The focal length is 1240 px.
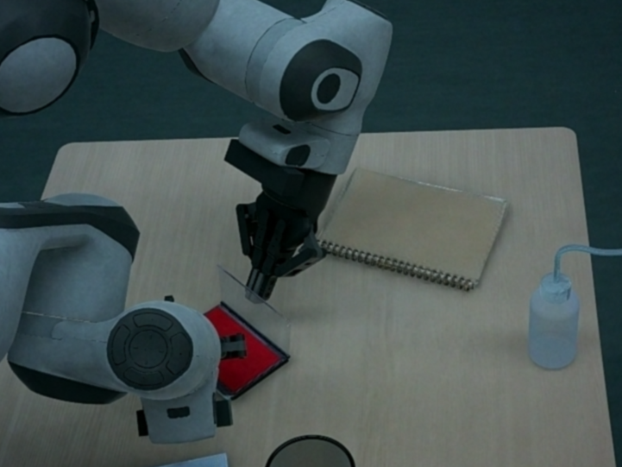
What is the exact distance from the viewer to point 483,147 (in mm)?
1641

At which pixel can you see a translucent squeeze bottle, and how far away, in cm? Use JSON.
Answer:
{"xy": [558, 339], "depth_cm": 131.5}

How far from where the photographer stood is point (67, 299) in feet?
3.52

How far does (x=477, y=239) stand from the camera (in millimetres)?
1496

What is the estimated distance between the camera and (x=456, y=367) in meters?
1.36

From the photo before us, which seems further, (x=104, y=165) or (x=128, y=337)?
(x=104, y=165)

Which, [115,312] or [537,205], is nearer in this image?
[115,312]

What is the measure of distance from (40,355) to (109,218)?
13.2 cm

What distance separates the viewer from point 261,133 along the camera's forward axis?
1286mm

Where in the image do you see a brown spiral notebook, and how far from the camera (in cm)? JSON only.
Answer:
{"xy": [449, 243], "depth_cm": 149.8}

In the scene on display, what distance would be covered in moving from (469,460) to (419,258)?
0.972ft

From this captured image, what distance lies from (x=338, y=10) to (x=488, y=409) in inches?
17.56

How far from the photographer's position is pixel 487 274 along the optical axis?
4.809 feet

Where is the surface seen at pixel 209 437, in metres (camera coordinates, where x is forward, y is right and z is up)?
(1.181, -0.097, -0.194)

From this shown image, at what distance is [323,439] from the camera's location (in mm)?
1183

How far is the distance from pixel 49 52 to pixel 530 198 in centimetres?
82.4

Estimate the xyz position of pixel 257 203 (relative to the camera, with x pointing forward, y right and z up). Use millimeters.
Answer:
(1385, -60, 34)

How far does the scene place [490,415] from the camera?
1.31 metres

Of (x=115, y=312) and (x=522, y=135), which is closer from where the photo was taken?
(x=115, y=312)
